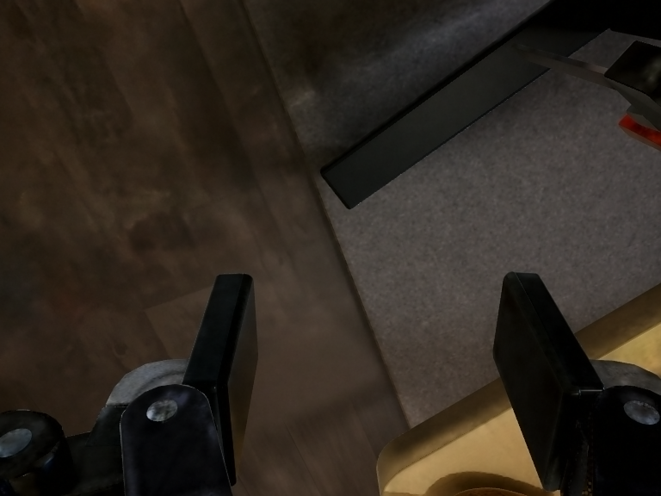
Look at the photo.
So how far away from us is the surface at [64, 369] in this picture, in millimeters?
1207 millimeters.

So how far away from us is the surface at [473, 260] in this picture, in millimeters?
1142 millimeters.

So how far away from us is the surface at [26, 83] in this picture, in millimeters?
972 millimeters.

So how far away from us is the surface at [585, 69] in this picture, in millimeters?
355 millimeters.

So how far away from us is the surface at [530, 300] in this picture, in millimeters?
112 millimeters.

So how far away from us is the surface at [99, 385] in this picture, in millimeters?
1227 millimeters.

